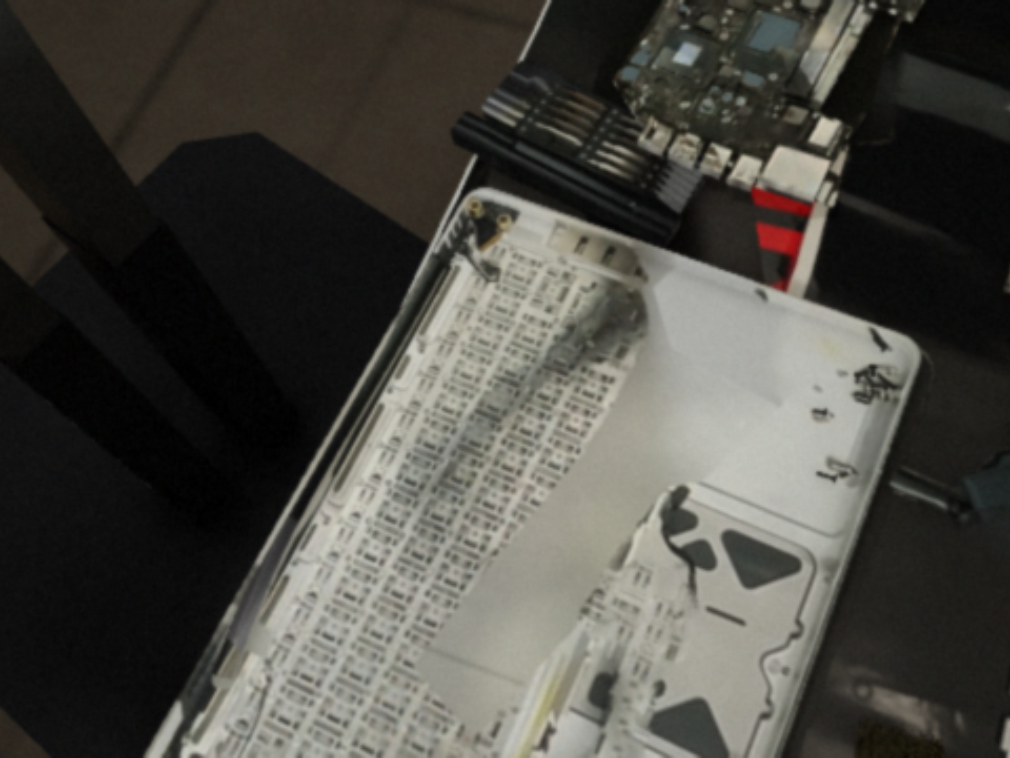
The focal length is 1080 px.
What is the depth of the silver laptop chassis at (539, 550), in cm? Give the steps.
True span ~ 23.9 cm
Opposite edges: (307, 468), (818, 650)
Apparent span = sqrt((818 - 307)**2 + (650 - 468)**2) = 542 px
Distance from the camera = focal length * true span / apparent span = 1080 * 23.9 / 542 = 47.6 cm
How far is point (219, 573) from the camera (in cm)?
101.7
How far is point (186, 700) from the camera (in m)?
0.457
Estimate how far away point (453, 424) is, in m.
0.506
